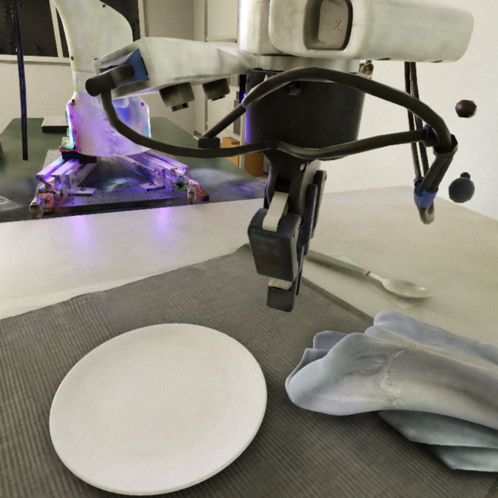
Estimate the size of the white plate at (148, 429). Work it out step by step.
Actual size ≈ 13.7 cm
Edges: (53, 444), (263, 374)
Size in pixels = √((263 - 53)² + (444 - 374)²) = 221 px
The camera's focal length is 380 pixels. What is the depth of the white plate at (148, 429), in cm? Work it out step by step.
Depth = focal length × actual size / size in pixels = 380 × 13.7 / 221 = 23.6 cm
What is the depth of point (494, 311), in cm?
39.3
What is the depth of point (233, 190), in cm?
79.7
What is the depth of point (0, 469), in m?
0.218
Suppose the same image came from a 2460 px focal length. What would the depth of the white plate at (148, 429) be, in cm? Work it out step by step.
Depth = focal length × actual size / size in pixels = 2460 × 13.7 / 221 = 152.5 cm
